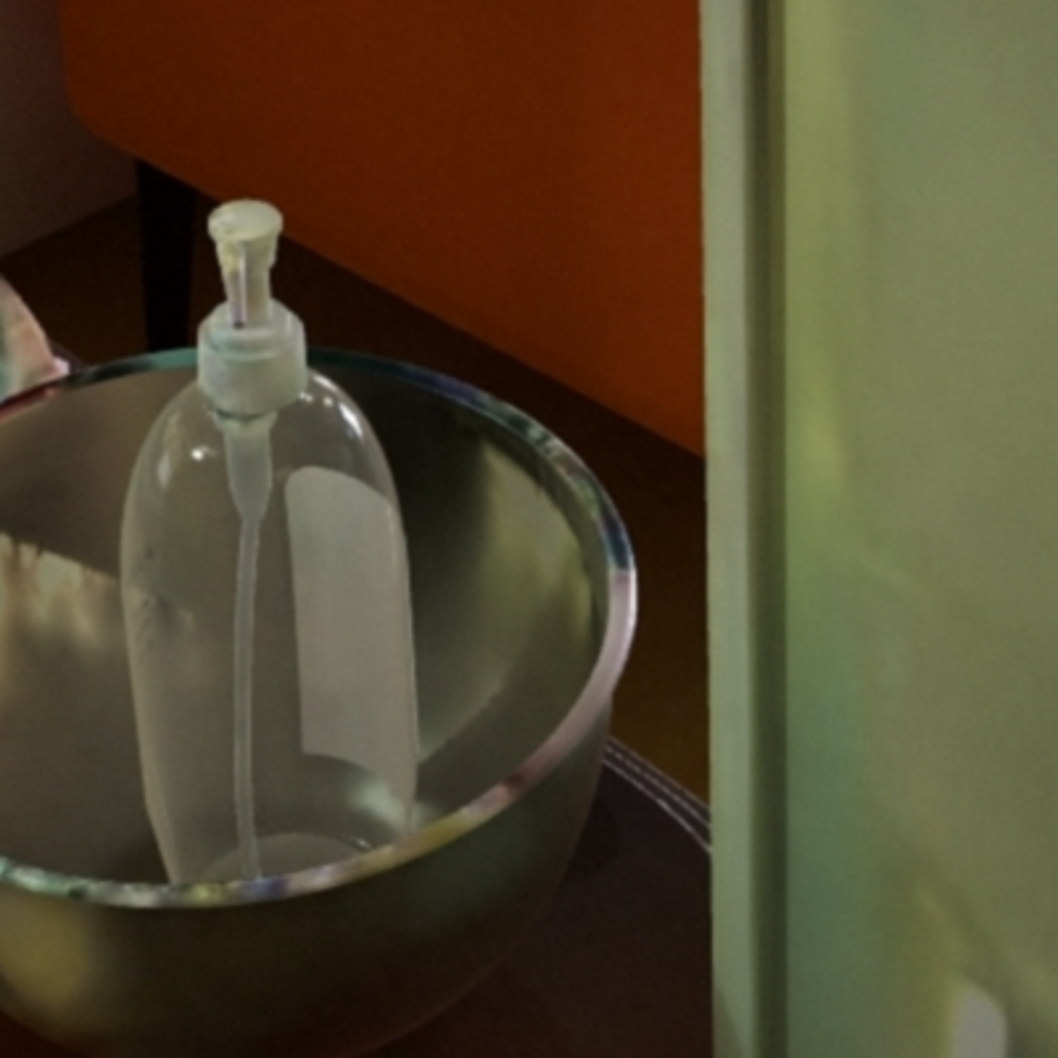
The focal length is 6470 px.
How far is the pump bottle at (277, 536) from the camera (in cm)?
191.8
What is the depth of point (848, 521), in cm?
174.8
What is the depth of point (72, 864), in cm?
204.2
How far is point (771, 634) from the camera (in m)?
1.80
